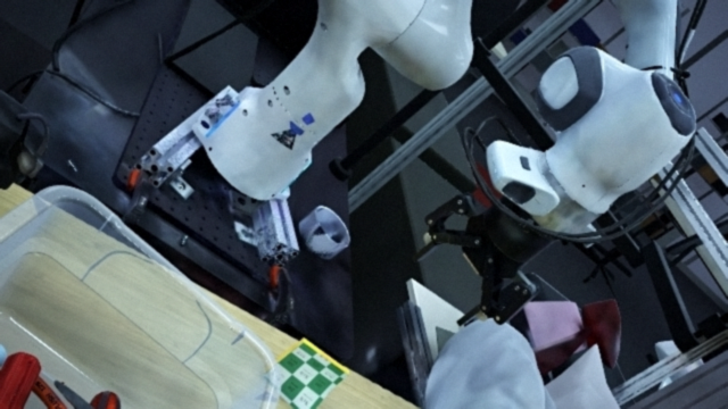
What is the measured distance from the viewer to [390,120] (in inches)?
58.39

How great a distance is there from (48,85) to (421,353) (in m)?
1.019

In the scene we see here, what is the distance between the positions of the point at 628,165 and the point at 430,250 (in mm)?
264

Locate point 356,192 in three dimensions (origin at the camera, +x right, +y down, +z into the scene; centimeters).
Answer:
(-2.3, -3.7, 228.6)

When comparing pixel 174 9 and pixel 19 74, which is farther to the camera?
pixel 19 74

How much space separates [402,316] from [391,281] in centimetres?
55.8

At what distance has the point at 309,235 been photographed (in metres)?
1.266

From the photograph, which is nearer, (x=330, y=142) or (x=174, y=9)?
(x=174, y=9)

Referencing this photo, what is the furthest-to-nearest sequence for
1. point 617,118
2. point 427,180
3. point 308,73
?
point 427,180 → point 308,73 → point 617,118

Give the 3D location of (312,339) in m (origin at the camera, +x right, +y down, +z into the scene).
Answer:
(-0.078, 0.203, 1.117)

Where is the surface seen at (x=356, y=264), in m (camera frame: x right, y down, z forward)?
(-0.026, 0.207, 2.578)

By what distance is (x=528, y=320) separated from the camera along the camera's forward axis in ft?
5.217

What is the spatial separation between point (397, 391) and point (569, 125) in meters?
1.633

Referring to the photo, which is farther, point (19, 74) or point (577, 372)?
point (19, 74)

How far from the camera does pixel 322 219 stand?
52.52 inches

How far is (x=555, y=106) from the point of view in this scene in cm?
76.9

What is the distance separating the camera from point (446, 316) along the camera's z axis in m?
1.954

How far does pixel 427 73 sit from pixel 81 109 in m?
0.484

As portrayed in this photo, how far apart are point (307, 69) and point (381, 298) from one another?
1.439 meters

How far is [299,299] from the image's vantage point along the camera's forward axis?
115.8cm

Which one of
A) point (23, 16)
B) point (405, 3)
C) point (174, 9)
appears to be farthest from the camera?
point (23, 16)

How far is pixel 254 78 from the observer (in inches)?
56.82

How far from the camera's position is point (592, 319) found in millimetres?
1559
